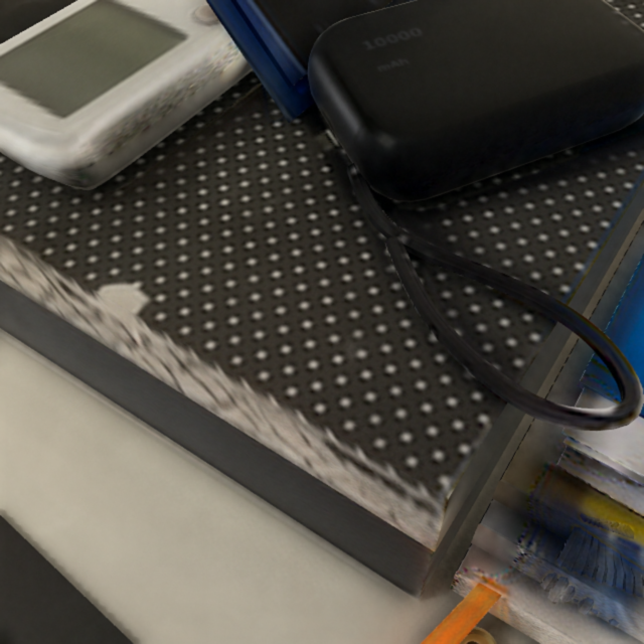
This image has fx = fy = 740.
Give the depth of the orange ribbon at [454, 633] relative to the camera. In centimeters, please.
20.1 centimeters.
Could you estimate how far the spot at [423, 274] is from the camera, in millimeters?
171 millimeters.
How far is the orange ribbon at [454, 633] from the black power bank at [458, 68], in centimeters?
14.9 centimeters.
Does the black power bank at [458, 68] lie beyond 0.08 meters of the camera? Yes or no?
Yes.
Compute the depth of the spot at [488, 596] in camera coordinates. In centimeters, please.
20.2 centimeters.
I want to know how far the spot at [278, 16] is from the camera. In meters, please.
0.204 meters.
